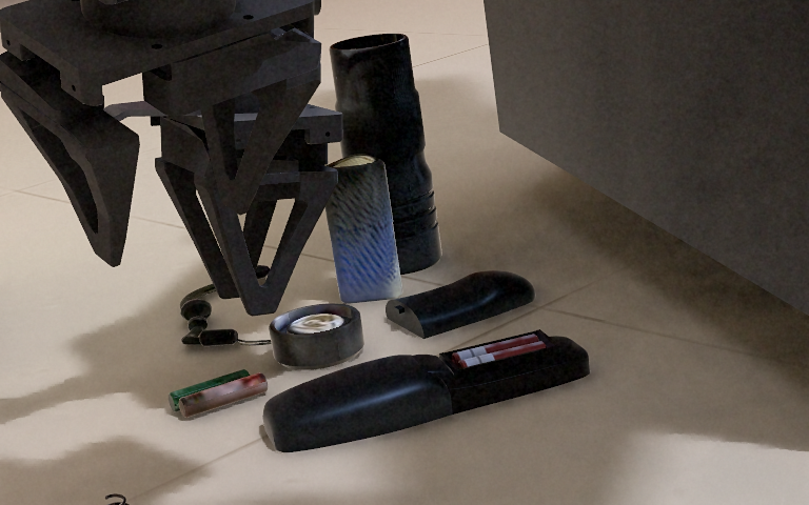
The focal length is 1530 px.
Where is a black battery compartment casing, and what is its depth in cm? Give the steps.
Pixel: (472, 380)
Opposite edges: (264, 425), (581, 346)
Size in the image = sqrt((581 - 264)**2 + (425 - 346)**2) = 327 px
Real size ~ 16.0 cm
Distance from the camera = focal length * real size / size in the image = 1530 * 16.0 / 327 = 74.9 cm
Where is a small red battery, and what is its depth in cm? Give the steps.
Pixel: (250, 388)
Opposite edges: (180, 408), (267, 380)
Size in the image = sqrt((267 - 180)**2 + (408 - 380)**2) = 91 px
Real size ~ 4.6 cm
Distance from the camera = focal length * real size / size in the image = 1530 * 4.6 / 91 = 77.3 cm
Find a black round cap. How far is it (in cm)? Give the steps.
Pixel: (298, 332)
Opposite edges: (271, 344), (362, 329)
Size in the image = sqrt((362 - 271)**2 + (344 - 329)**2) = 92 px
Real size ~ 4.8 cm
Distance from the camera = focal length * real size / size in the image = 1530 * 4.8 / 92 = 79.8 cm
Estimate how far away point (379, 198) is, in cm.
87.3
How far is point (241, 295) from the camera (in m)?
0.748
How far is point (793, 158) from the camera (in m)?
0.636
